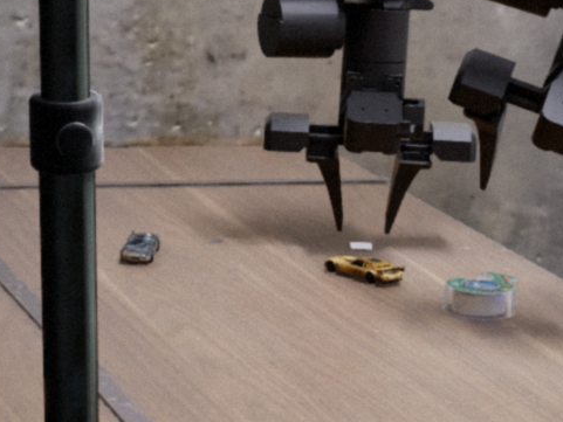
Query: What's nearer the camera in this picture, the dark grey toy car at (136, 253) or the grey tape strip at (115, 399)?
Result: grey tape strip
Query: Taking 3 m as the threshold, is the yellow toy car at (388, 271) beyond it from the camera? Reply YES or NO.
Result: NO
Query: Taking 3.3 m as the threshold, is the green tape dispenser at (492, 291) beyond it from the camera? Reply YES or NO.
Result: NO
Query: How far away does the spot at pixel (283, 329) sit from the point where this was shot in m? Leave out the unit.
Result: 1.76
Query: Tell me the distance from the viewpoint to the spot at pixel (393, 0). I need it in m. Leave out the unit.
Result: 2.01
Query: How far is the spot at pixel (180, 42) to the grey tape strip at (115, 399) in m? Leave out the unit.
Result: 1.04
